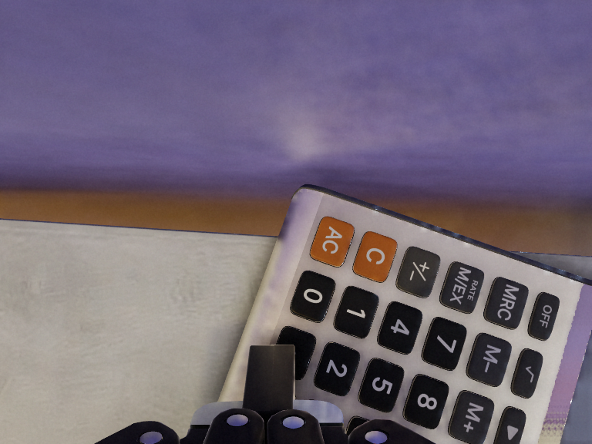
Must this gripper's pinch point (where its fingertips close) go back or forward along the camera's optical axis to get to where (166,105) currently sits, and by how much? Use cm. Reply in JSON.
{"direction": "back", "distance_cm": 3.9}

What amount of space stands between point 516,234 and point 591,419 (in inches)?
6.69

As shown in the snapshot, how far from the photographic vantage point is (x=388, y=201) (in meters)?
0.27

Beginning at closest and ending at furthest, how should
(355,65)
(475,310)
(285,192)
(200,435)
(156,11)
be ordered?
(156,11)
(355,65)
(200,435)
(475,310)
(285,192)

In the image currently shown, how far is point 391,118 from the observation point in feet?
0.53

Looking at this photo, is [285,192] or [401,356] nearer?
[401,356]

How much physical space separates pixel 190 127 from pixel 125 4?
0.07 meters

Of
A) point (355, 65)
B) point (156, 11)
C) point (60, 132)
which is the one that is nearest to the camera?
point (156, 11)

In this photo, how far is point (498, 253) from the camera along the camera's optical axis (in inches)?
8.15

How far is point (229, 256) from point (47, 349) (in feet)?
0.21

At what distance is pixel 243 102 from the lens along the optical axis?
15.3 cm

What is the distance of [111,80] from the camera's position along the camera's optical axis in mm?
141

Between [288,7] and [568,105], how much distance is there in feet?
0.25

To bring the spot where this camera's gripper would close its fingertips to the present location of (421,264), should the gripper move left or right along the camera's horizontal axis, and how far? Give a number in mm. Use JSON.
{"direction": "right", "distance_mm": 45}

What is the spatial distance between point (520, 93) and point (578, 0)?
1.64 inches

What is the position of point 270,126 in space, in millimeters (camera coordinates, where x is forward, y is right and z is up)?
(172, -7, 24)

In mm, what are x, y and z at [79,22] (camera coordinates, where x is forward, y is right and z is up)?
(114, -37, 34)

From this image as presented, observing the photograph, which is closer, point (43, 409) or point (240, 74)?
point (240, 74)

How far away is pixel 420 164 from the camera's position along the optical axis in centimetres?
20.8

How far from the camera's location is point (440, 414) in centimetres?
19.7

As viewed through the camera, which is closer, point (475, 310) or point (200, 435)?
point (200, 435)

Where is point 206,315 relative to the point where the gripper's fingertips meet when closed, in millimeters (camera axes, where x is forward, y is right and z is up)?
(18, -21, 15)

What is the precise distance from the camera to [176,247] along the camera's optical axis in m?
0.22

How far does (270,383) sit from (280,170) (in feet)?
0.25

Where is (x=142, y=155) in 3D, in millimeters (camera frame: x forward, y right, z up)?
(205, -46, 20)

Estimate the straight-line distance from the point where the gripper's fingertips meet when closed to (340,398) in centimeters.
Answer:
2.2

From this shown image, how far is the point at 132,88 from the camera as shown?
0.15 metres
